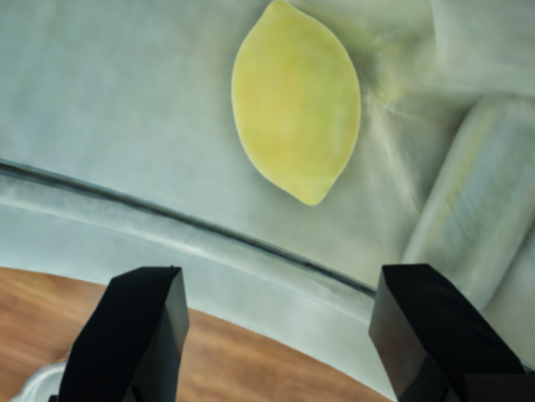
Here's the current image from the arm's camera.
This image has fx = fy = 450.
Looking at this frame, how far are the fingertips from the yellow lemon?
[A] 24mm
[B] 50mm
[B] 50mm
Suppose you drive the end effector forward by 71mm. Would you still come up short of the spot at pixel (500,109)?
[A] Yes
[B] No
[B] No
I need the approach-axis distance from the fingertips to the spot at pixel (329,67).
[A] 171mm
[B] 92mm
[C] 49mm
[C] 49mm
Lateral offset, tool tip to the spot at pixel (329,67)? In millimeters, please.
Right: 15mm.
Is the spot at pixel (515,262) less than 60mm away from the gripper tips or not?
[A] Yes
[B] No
[B] No
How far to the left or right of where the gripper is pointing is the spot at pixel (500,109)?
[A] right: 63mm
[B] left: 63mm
[A] right: 63mm
